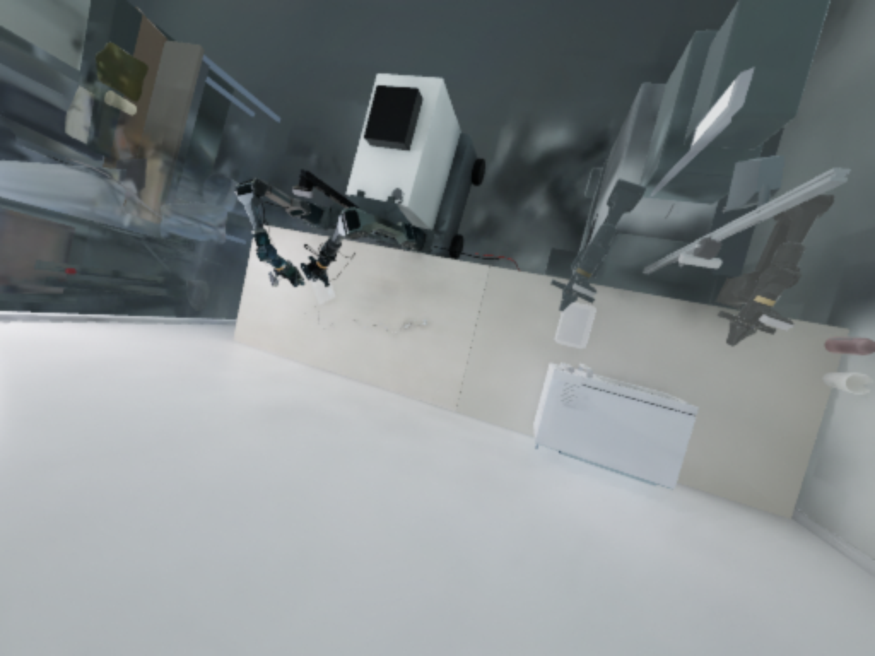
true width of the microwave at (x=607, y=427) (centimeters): 30.5
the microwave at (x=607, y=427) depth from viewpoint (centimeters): 103.4
